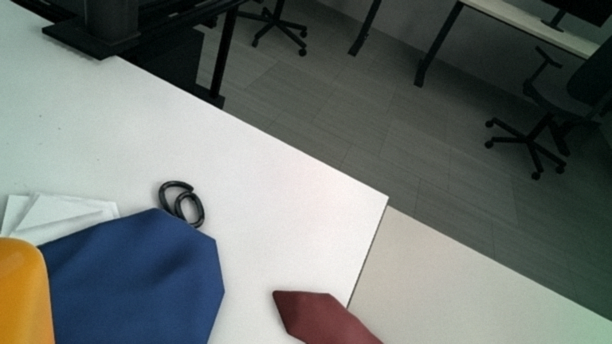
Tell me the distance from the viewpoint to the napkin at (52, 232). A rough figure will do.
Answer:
46 centimeters.
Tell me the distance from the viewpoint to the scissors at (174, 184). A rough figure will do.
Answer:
58 centimeters.
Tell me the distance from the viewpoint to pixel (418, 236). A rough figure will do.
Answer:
69 centimeters.
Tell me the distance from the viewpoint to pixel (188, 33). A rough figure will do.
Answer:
145 centimeters.
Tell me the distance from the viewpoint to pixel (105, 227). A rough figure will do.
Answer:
47 centimeters.
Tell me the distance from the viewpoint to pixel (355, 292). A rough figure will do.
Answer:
56 centimeters.
